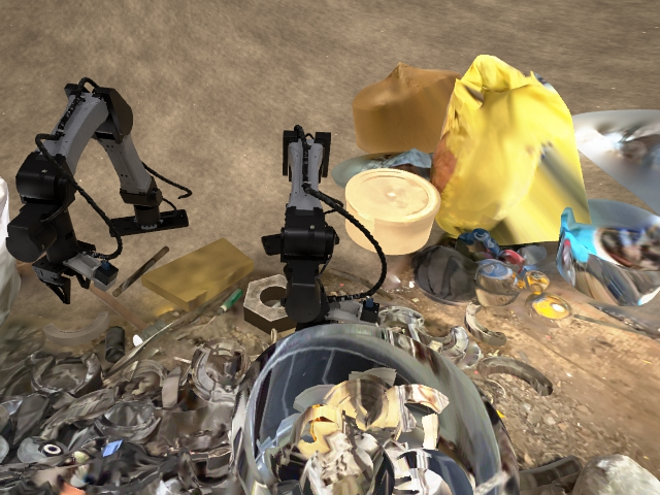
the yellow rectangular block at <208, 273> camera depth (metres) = 1.29
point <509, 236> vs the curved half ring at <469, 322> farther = point <509, 236>
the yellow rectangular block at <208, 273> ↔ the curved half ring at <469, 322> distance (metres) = 0.61
